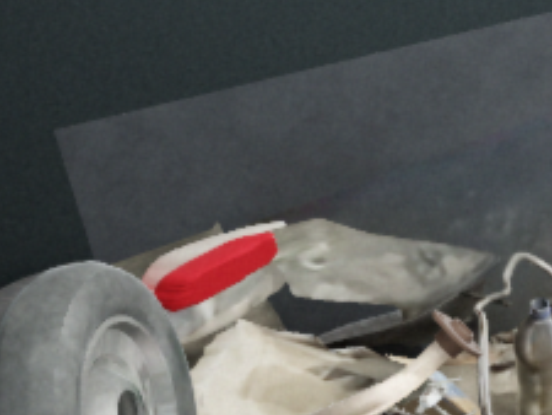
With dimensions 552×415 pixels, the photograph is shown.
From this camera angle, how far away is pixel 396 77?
2008mm

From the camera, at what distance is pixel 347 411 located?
167.5 centimetres

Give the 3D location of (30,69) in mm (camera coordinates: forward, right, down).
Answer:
(1883, -310, -176)

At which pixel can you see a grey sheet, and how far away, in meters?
[366, 259], 2.008 meters

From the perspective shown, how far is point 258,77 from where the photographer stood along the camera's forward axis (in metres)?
1.961

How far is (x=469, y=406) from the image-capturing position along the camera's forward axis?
2.043m

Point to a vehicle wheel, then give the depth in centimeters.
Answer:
(84, 386), 171.6 centimeters

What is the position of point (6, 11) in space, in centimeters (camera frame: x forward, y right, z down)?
(182.4, -33.1, -24.2)

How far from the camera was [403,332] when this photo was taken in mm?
2282

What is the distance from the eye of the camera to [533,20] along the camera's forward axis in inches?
78.61

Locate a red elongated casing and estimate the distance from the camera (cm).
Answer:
(217,268), 195.8 cm

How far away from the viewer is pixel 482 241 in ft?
7.336

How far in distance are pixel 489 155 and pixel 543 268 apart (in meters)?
0.205

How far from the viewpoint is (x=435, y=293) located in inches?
79.08

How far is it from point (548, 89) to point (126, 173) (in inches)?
24.27
